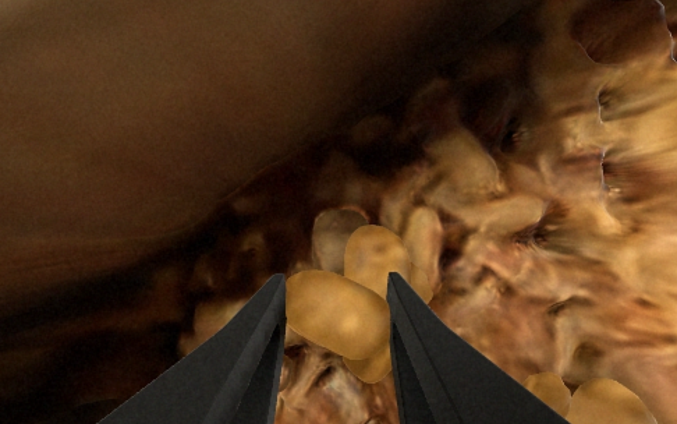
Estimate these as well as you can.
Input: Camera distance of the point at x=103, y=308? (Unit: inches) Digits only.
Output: 5.5
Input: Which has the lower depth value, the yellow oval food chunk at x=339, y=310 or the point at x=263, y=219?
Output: yellow oval food chunk at x=339, y=310
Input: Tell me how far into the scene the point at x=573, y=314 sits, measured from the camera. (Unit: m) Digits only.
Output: 0.122
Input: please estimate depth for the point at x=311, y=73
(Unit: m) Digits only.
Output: 0.101
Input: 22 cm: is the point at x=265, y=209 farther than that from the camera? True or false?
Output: False.
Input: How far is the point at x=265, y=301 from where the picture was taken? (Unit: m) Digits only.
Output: 0.088
